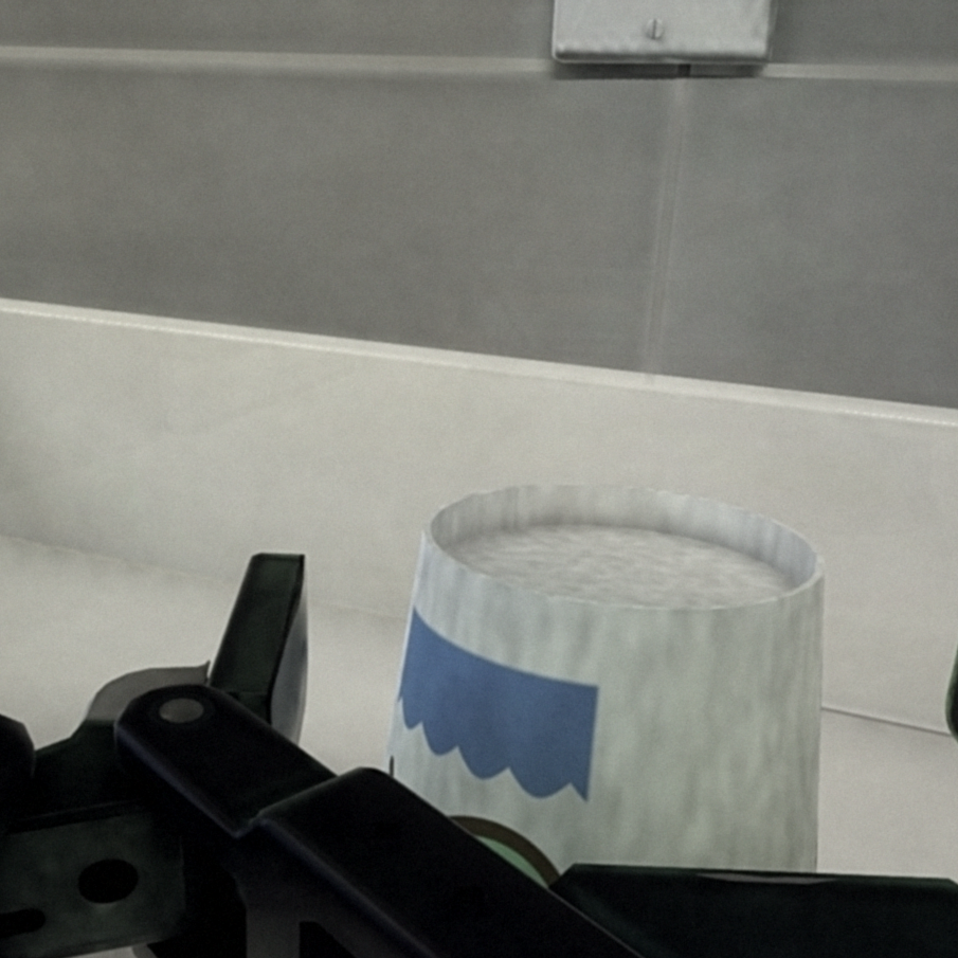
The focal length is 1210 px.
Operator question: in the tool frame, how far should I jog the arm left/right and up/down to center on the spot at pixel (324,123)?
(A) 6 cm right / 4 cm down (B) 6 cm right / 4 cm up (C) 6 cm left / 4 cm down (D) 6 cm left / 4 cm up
D
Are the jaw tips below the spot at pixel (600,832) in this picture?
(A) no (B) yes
A
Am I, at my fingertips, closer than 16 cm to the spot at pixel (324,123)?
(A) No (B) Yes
A
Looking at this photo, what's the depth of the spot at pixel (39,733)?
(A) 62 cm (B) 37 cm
B
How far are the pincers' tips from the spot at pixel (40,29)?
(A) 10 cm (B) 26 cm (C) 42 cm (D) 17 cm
C
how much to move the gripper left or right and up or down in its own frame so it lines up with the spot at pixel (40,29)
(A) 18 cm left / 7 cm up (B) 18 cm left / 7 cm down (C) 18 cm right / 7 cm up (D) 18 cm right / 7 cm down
A
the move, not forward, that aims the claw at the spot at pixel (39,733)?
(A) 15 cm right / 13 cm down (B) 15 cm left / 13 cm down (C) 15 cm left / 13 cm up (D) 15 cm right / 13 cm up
B
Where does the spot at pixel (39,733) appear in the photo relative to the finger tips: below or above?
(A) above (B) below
B
